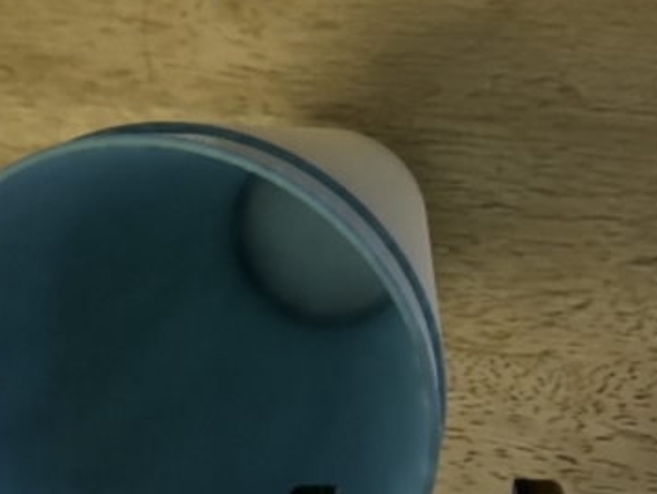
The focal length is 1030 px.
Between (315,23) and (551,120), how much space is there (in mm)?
69

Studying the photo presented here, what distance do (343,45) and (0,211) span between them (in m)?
0.135

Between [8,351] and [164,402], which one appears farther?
[164,402]

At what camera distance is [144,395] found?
8.95 inches

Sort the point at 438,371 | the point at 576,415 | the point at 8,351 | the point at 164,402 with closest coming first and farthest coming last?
the point at 438,371, the point at 8,351, the point at 164,402, the point at 576,415

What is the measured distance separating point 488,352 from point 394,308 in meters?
0.042

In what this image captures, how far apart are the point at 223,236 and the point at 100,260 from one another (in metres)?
0.061

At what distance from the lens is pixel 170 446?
0.221 m

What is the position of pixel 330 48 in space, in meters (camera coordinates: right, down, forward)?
(0.001, -0.054, 0.283)

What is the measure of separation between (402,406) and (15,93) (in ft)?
0.533

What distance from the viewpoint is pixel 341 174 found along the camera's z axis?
0.172 m

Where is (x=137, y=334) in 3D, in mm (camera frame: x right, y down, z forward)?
(-42, 20, 234)

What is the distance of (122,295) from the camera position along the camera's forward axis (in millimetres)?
231

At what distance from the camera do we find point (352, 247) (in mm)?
278

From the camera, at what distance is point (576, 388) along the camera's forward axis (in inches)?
11.49

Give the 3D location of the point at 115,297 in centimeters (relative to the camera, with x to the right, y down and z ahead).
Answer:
(-4.6, 1.1, 22.8)

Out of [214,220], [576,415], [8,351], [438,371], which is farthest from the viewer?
[576,415]

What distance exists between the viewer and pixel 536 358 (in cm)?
29.2

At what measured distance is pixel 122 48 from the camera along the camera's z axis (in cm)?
29.5

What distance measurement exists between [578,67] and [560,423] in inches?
4.02

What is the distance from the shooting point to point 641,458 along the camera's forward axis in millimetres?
293

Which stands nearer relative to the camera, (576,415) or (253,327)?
(253,327)

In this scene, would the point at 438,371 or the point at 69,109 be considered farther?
the point at 69,109
